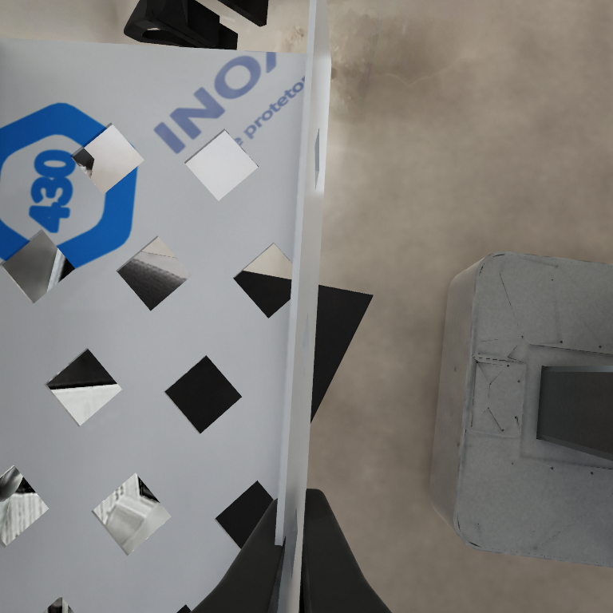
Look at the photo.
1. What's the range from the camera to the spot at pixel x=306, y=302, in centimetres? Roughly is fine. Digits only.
11
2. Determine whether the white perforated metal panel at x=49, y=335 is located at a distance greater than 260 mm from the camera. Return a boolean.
false
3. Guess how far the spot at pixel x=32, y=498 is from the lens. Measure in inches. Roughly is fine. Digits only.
17
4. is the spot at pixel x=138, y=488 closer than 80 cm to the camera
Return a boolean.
true
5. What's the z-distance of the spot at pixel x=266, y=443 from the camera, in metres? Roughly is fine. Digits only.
0.13
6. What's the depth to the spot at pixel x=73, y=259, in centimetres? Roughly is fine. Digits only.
14
